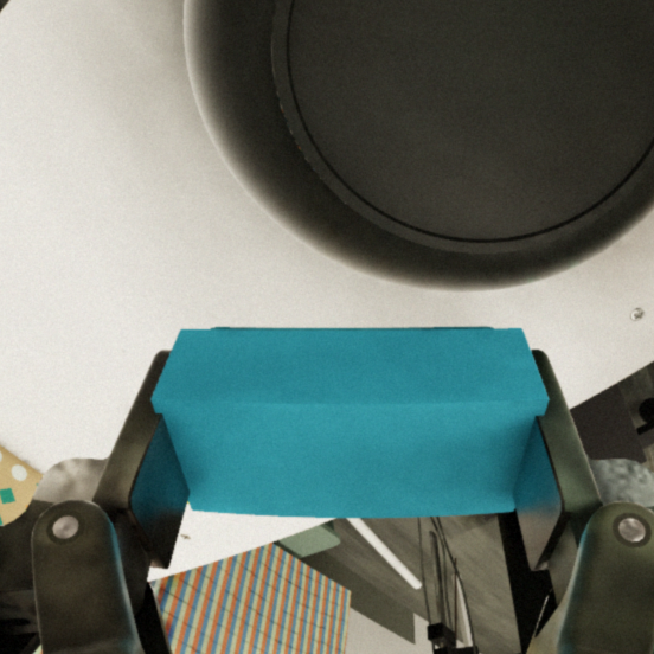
Answer this for the image: the blue building block toy at pixel [280, 395] closer to the camera than point [79, 46]?
yes
Work out how far point [345, 595] is from the camera's viewpoint. Give it in cm.
I'd estimate 158.7 cm.
Point [15, 1] — depth? Give it in cm.
The depth is 15.3 cm.
Which is closer to the camera if you compare point [640, 482] and point [327, 543]?
Point [640, 482] is closer to the camera.
distance from camera to point [433, 379]? Give it in cm.
Its depth is about 8.7 cm.
What distance is there between the blue building block toy at pixel [280, 395] and point [15, 1]? Give it in cm.
My estimate is 18.0 cm.
